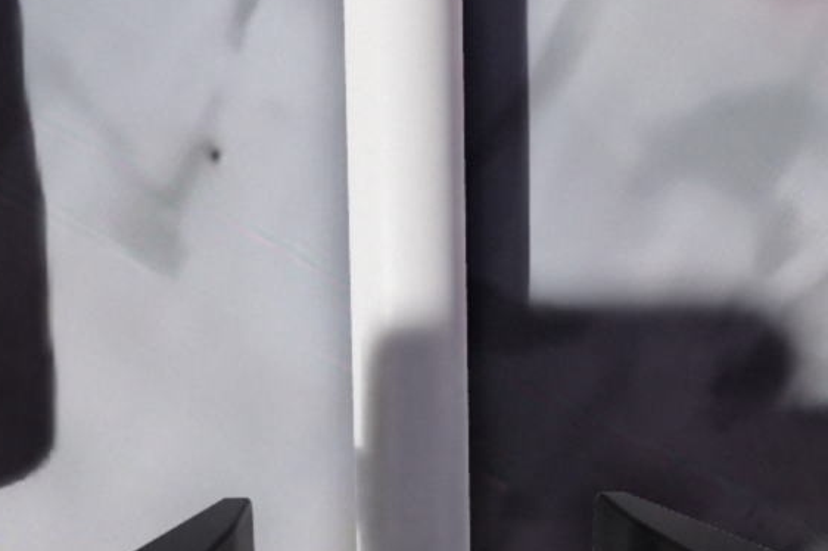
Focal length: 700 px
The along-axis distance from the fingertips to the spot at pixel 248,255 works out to 0.03 meters.
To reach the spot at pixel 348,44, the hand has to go left.
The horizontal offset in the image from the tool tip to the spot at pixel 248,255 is 0.03 meters to the left.
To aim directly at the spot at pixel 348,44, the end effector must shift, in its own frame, up.
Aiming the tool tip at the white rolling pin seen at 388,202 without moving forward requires 0.01 meters to the left and 0.05 meters up.
